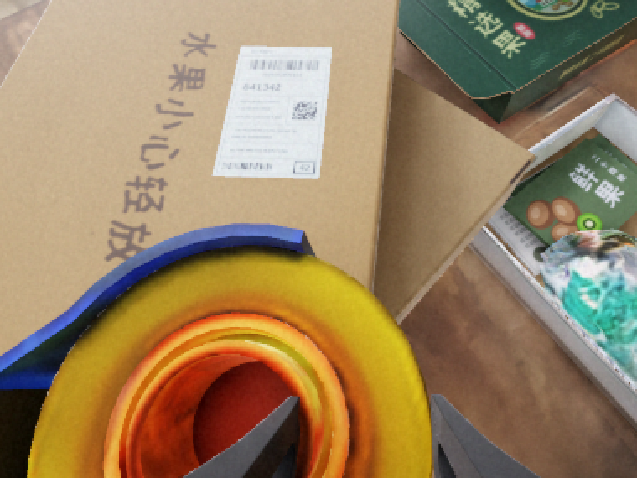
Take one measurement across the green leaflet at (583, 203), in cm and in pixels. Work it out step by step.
True span ≈ 13.3 cm
Opposite edges: (553, 165), (605, 229)
Span in pixels = √((605 − 553)² + (229 − 165)²) = 82 px
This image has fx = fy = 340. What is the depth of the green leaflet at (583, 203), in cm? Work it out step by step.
Depth = focal length × true span ÷ span in pixels = 340 × 13.3 ÷ 82 = 55.1 cm
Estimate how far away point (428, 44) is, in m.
0.608
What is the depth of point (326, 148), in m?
0.247
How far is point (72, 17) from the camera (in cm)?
29.9
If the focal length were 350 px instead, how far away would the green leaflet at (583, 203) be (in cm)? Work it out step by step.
Depth = focal length × true span ÷ span in pixels = 350 × 13.3 ÷ 82 = 56.8 cm
